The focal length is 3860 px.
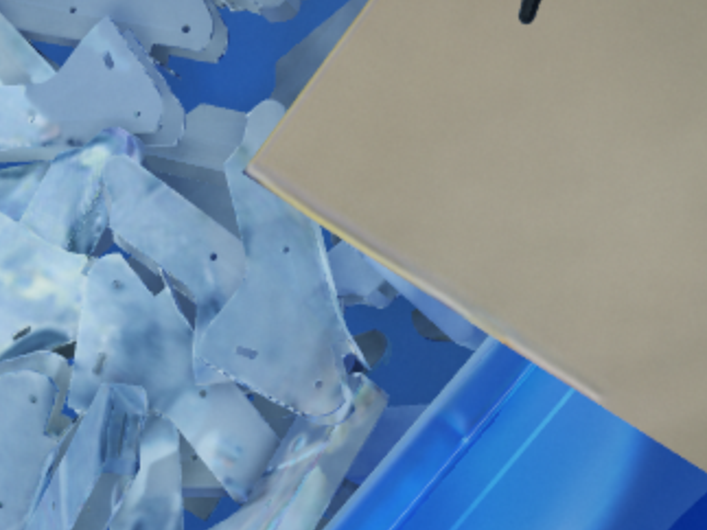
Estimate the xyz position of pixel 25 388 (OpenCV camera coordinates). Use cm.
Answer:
(-15.1, 5.7, 177.5)

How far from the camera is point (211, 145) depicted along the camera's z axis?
1.881 m

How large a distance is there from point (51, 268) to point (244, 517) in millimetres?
164

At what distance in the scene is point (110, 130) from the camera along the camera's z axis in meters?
1.827

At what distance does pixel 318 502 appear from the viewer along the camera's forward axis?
172.6 cm

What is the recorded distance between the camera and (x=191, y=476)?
5.970 ft

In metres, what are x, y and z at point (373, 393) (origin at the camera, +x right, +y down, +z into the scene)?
(0.009, 0.058, 1.739)

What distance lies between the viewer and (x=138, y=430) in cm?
174.4

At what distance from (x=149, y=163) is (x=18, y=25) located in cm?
10.9

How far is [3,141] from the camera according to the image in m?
1.886

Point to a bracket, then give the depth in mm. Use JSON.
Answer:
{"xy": [86, 465], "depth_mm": 1747}

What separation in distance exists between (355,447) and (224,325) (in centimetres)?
8.1

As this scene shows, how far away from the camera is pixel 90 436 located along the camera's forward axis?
5.729 ft

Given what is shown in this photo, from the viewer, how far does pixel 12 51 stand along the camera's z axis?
1933mm
